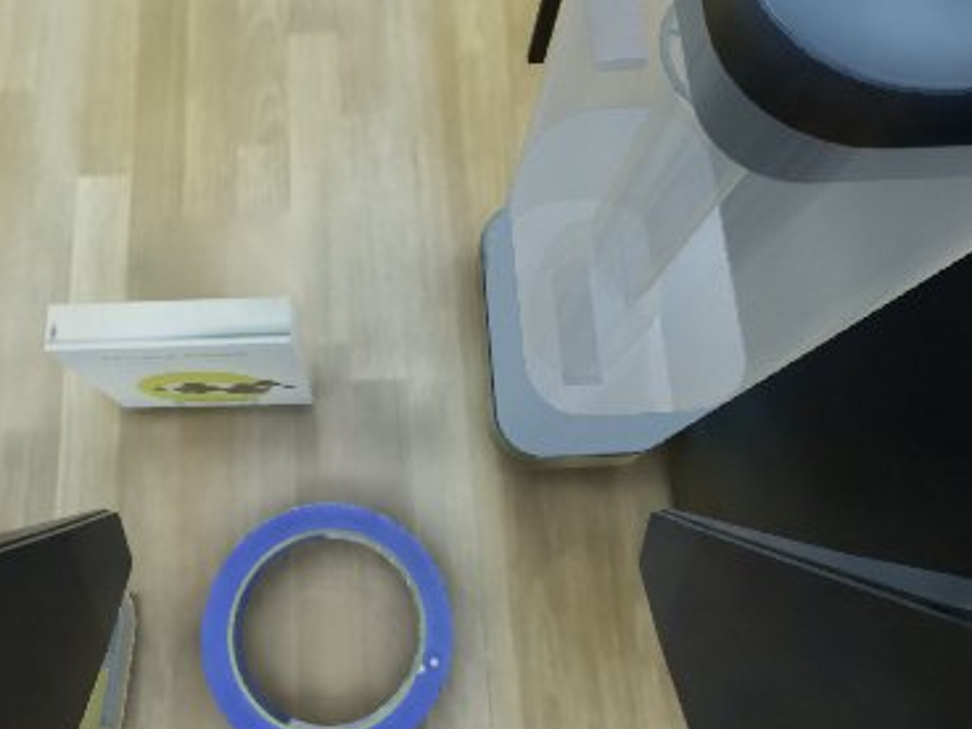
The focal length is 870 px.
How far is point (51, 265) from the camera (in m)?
0.428
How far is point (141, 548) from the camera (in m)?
0.387
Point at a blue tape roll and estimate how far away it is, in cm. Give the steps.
Position in the image: (416, 563)
Edges: (200, 636), (451, 636)
Span in the image = 451 - 200 = 251 px
Actual span ≈ 10.2 cm
Depth = focal length * actual span / span in the image = 870 * 10.2 / 251 = 35.4 cm
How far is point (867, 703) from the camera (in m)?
0.068
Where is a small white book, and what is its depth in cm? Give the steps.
Position in the image: (143, 344)
Edges: (55, 356), (305, 349)
Span in the image = sqrt((305 - 55)^2 + (356 - 349)^2) = 250 px
Actual span ≈ 9.1 cm
Depth = focal length * actual span / span in the image = 870 * 9.1 / 250 = 31.7 cm
